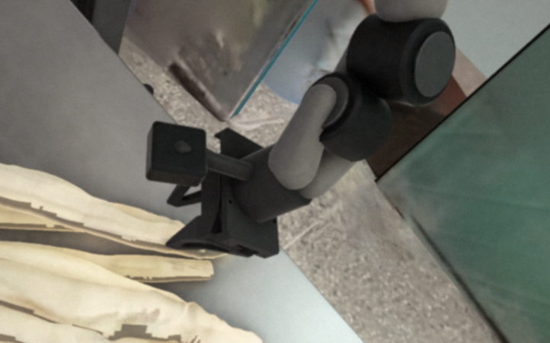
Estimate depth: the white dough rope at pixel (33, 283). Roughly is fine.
around 48 centimeters
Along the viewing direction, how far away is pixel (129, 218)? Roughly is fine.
around 56 centimeters
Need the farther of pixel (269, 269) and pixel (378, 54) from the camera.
pixel (269, 269)
